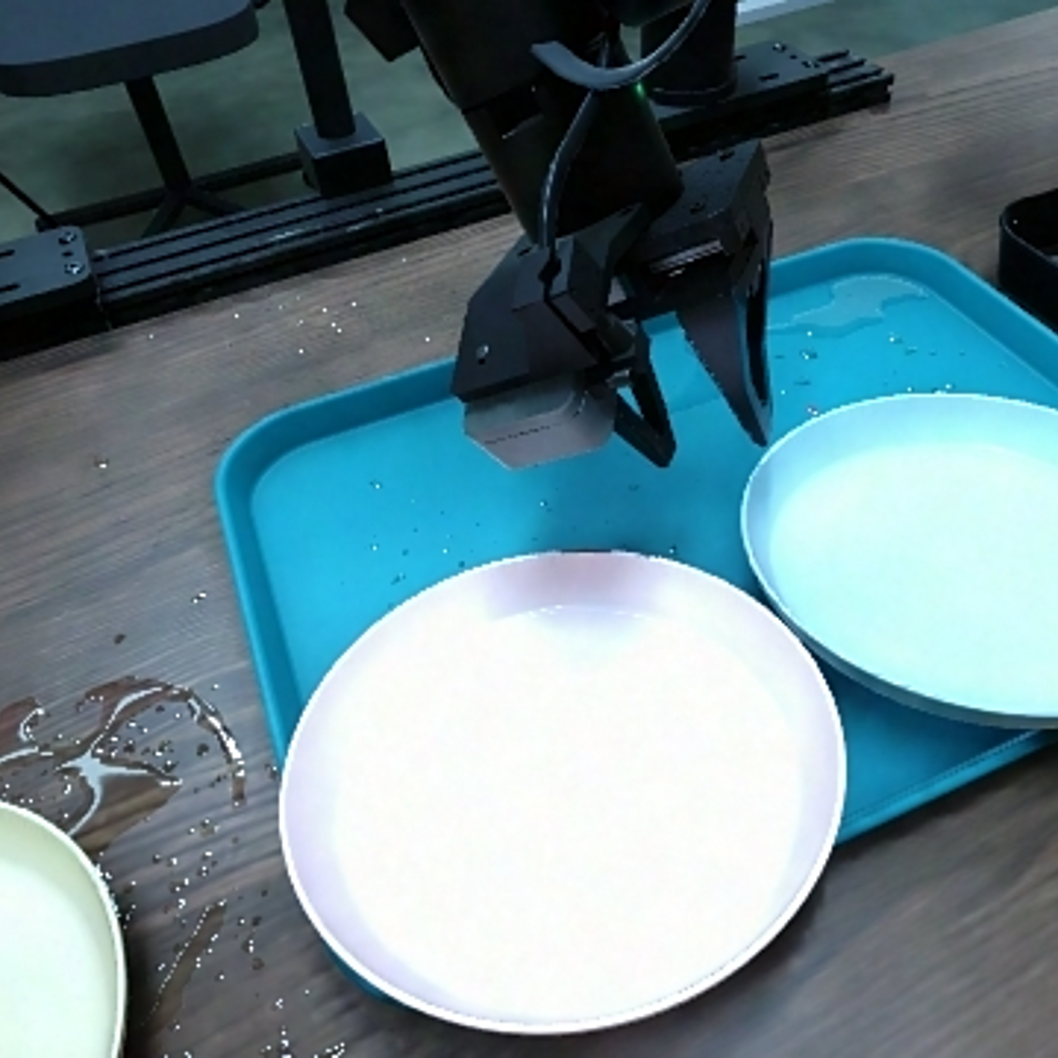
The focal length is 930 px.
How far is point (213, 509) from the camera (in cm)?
44.0
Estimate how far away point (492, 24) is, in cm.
27.2
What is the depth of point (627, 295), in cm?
30.8
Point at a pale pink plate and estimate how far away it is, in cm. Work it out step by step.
Pixel: (680, 765)
Opposite edges: (279, 792), (845, 792)
Apparent size = 845 - 279 = 566 px
Physical size ~ 18.3 cm
Distance = focal length * physical size / apparent size = 930 * 18.3 / 566 = 30.1 cm
